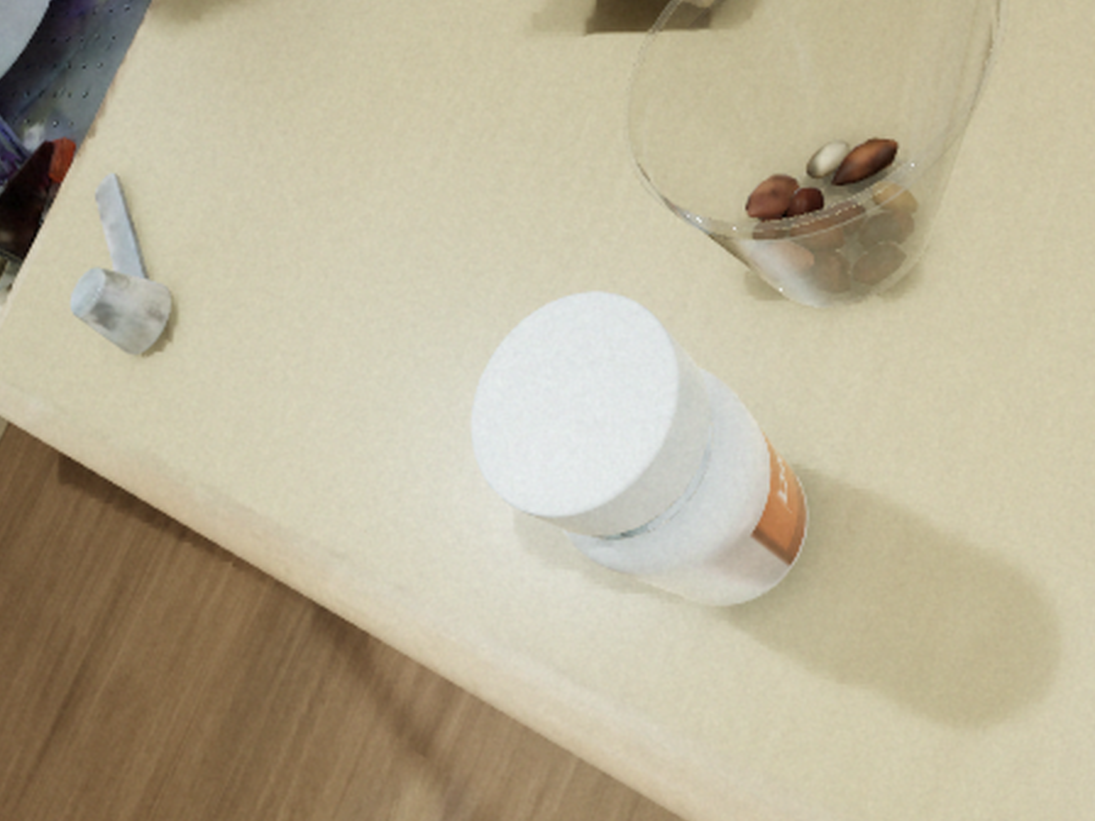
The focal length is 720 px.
est. distance the white cylinder @ <597, 433> to the grey measuring scoop @ <120, 321> = 0.350 m
camera depth of the grey measuring scoop @ <120, 321> = 0.356 m
the white cylinder @ <597, 433> real width = 0.047 m
the white cylinder @ <597, 433> distance from viewpoint = 0.127 m
